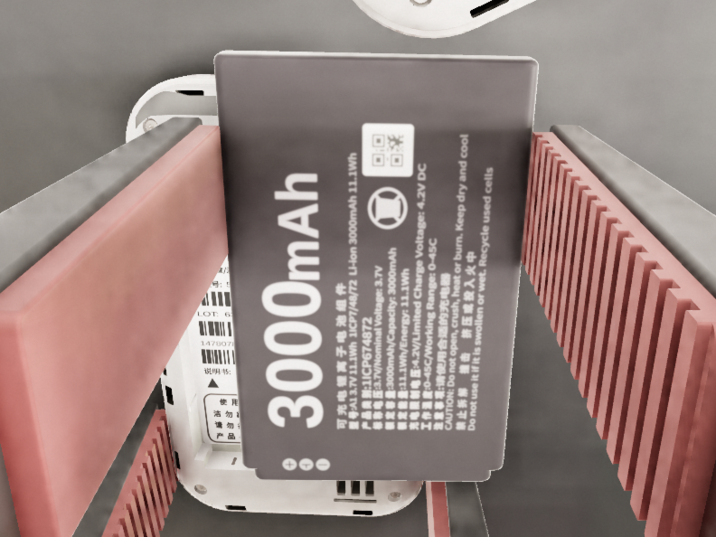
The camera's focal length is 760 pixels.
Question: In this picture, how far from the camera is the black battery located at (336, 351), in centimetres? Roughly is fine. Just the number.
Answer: 13

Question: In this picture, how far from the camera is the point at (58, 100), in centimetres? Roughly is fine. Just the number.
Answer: 17

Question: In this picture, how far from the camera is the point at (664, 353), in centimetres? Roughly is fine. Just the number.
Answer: 6

